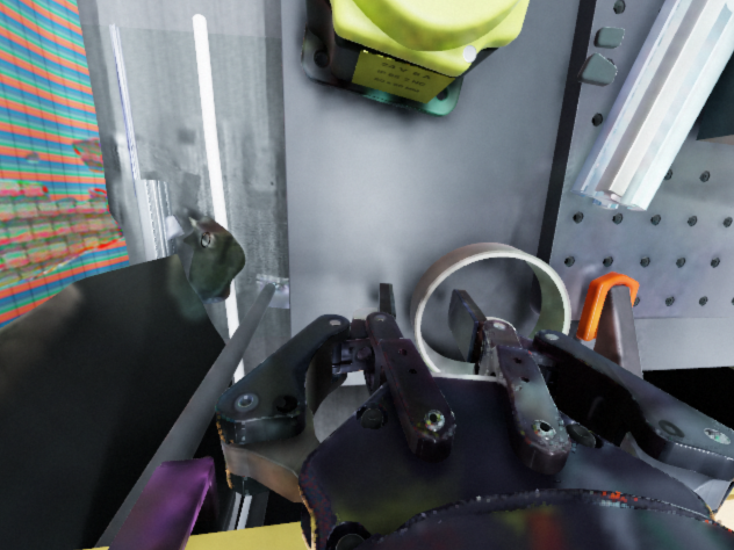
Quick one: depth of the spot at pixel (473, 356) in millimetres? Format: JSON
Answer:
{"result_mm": 139}
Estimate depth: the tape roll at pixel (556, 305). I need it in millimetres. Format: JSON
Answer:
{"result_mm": 167}
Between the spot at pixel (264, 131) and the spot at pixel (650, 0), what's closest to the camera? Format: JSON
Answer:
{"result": "spot at pixel (650, 0)"}
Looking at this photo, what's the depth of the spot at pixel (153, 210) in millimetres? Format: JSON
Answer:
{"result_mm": 839}
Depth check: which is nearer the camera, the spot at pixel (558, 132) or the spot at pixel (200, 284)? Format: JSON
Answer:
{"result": "spot at pixel (558, 132)"}
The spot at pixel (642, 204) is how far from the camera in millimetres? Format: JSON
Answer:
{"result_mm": 150}
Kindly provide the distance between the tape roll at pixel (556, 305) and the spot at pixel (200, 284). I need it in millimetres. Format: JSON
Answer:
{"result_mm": 880}
